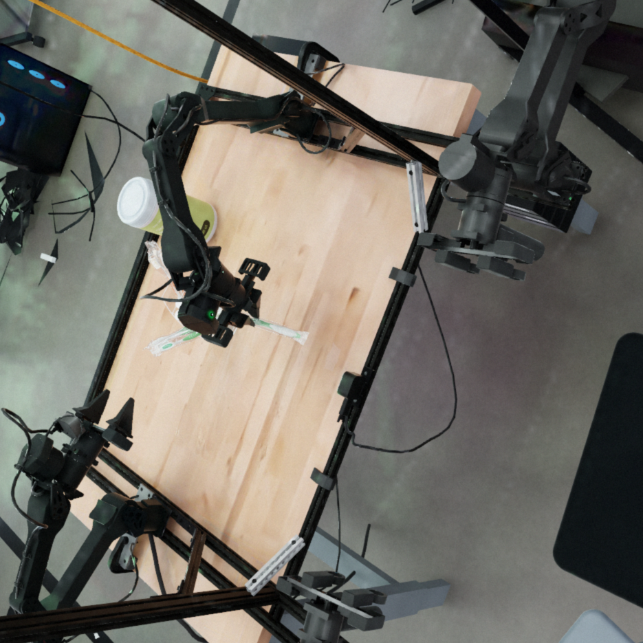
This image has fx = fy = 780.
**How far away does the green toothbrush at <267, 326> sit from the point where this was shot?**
5.0 ft.

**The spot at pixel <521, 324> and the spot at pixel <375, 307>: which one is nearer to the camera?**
The spot at pixel <375, 307> is in front.

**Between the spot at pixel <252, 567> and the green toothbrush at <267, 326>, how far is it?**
I'd say 1.6 ft.

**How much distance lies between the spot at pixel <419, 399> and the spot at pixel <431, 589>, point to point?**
About 1.8 ft.

